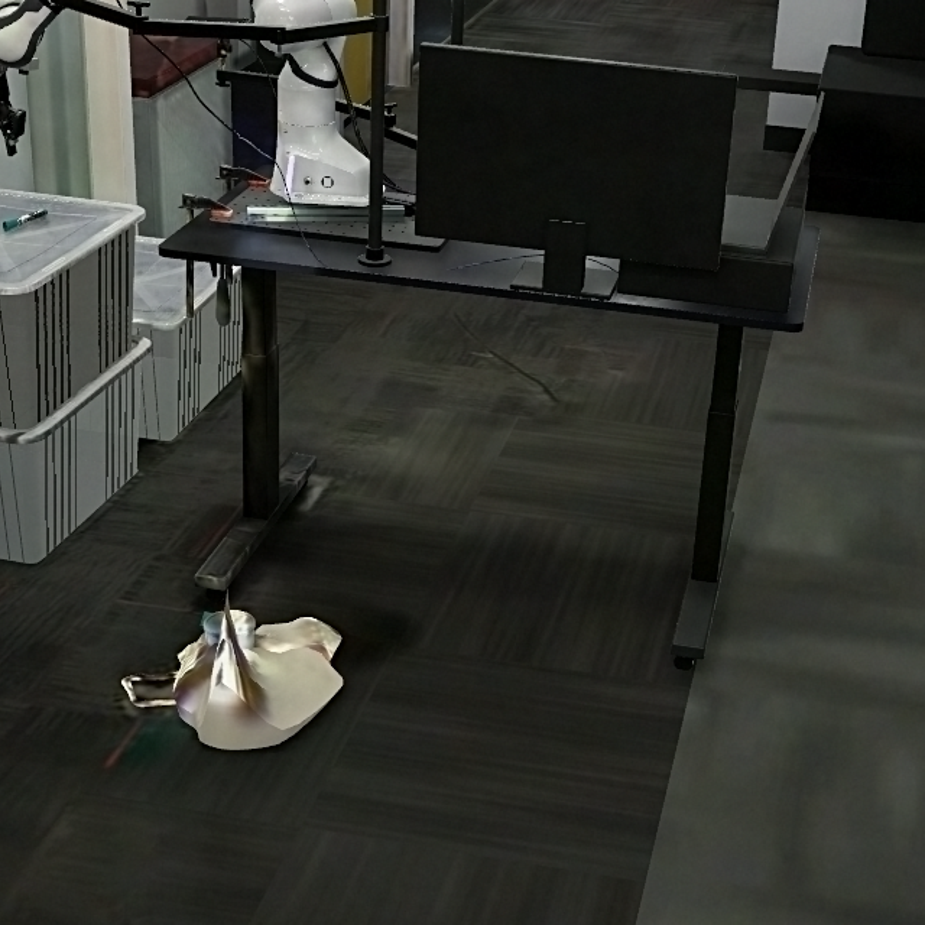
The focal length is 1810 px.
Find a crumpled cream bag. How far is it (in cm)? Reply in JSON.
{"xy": [257, 708], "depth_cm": 317.7}
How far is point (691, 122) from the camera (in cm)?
309.0
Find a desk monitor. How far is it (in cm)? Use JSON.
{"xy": [513, 178], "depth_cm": 318.7}
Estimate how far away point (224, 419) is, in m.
4.486
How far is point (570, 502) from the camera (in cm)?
417.6
